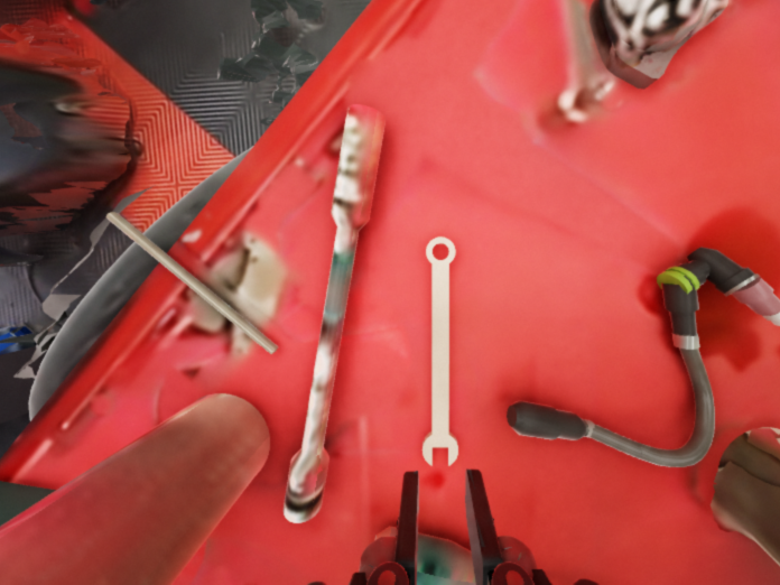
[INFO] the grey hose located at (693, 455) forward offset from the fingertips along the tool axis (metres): 0.039
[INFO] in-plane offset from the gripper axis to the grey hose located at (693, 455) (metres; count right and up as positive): (0.152, -0.014)
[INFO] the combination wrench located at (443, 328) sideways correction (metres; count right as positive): 0.004
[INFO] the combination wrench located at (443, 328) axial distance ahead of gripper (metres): 0.057
